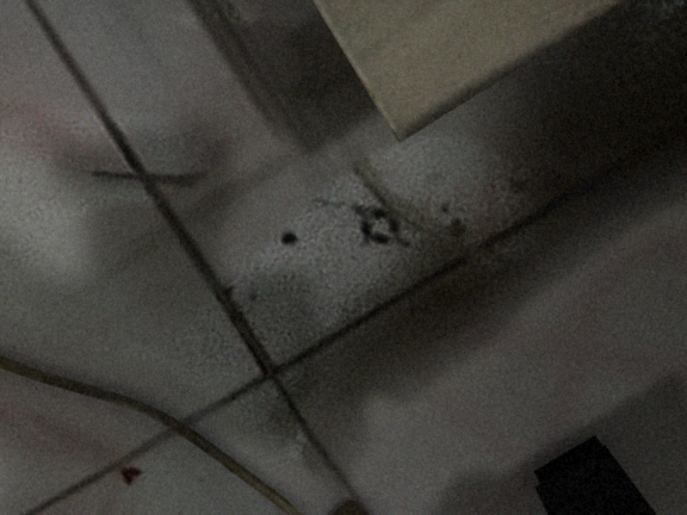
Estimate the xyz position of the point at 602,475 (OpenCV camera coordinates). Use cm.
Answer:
(12.5, 10.5, 40.8)

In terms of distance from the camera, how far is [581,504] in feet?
1.300

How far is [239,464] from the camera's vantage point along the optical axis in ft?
1.449

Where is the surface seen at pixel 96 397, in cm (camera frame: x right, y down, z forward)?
(-12.4, 7.0, 43.3)

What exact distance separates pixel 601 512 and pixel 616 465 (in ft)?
0.110

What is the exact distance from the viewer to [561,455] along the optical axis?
0.448m

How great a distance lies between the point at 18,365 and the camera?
43.0cm

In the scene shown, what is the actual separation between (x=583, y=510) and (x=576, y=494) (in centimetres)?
1.6

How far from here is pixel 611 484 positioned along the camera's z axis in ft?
1.302

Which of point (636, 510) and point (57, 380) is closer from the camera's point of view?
point (636, 510)

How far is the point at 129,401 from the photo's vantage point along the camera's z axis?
0.433m

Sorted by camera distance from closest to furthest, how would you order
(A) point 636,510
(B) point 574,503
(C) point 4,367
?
1. (A) point 636,510
2. (B) point 574,503
3. (C) point 4,367

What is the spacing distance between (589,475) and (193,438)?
0.199 m

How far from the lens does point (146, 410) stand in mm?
434

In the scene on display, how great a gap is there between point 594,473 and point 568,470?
0.019m

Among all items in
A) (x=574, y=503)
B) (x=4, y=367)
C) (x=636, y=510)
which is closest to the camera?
(x=636, y=510)

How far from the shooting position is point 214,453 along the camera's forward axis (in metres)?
0.438

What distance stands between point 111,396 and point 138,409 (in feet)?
0.050

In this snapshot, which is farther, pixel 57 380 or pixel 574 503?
pixel 57 380

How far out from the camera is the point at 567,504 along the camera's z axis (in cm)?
40.3

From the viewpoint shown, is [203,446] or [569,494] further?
[203,446]

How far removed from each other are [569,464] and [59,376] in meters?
0.263

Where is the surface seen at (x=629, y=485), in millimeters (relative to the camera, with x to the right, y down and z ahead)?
(131, 105, 388)
